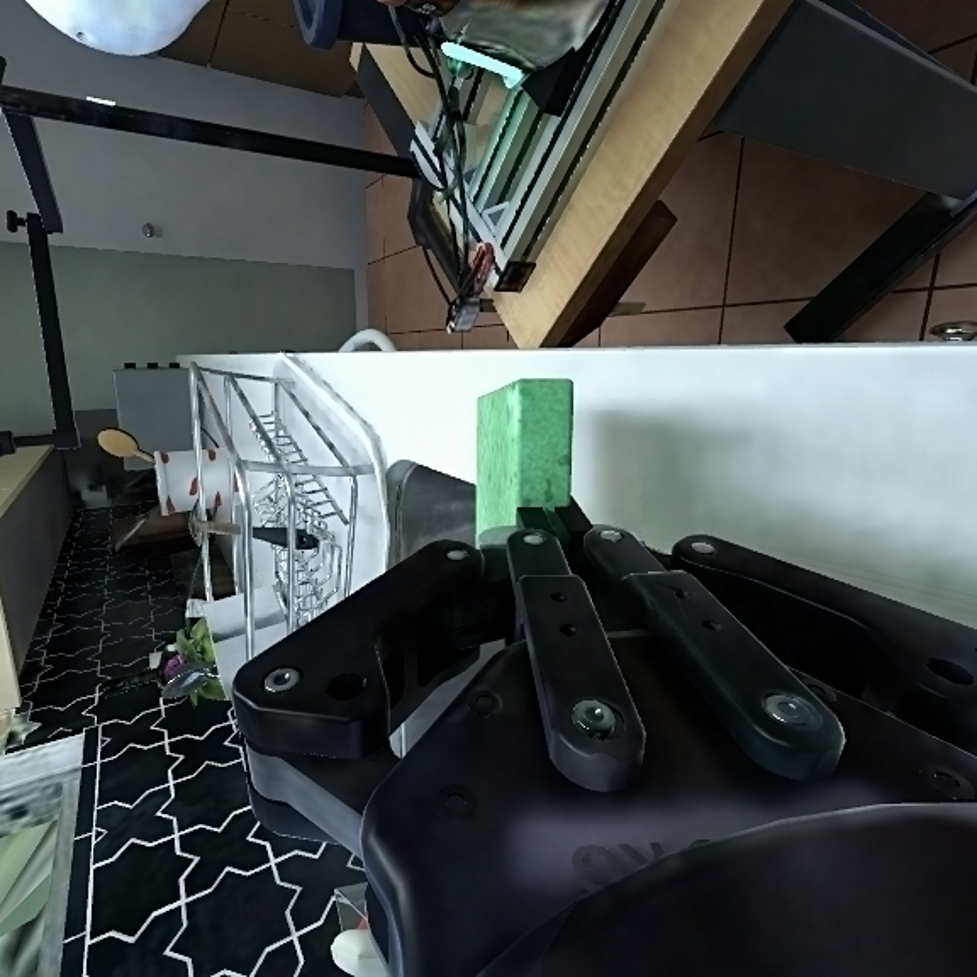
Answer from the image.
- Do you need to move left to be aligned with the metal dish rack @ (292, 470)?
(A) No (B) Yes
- (B)
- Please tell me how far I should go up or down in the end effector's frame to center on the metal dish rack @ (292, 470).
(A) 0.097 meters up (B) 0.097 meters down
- (B)
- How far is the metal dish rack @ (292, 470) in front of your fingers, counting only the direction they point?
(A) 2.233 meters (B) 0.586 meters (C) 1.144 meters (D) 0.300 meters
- (D)
